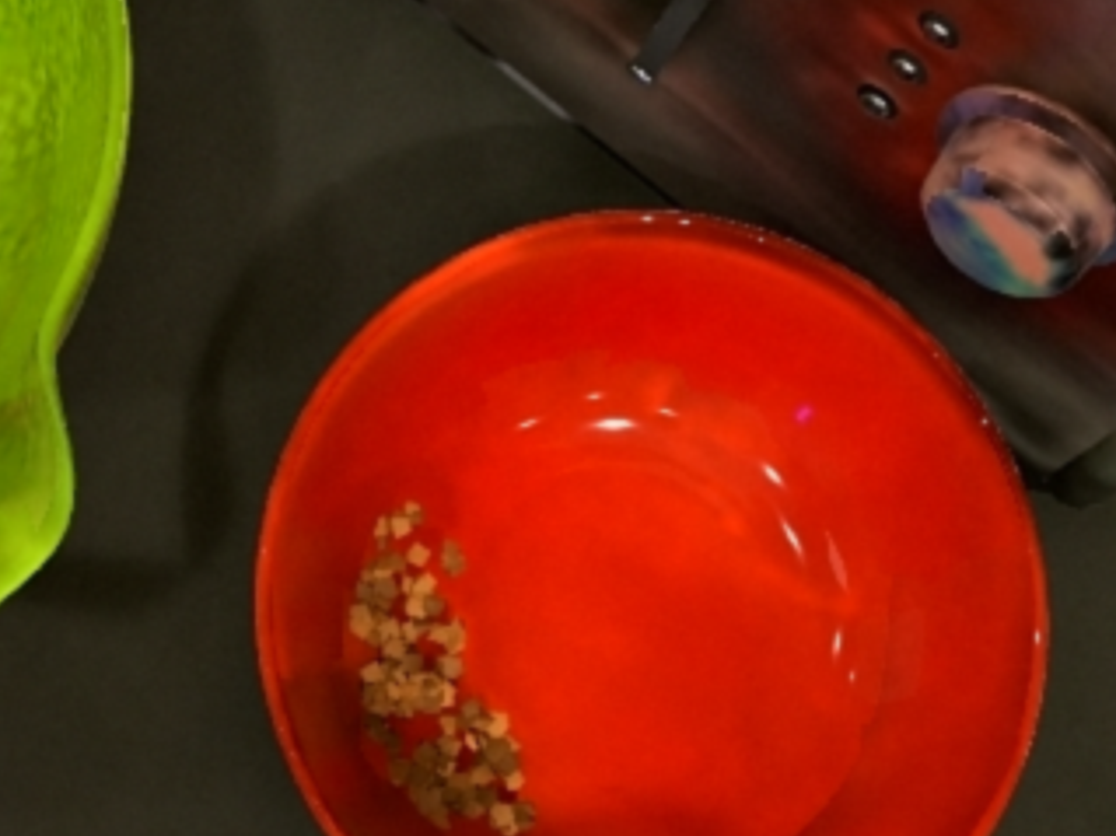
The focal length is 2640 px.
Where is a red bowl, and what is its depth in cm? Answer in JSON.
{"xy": [624, 557], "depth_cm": 50.2}
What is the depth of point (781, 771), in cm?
49.5
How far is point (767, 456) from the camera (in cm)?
50.7
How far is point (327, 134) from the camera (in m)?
0.530
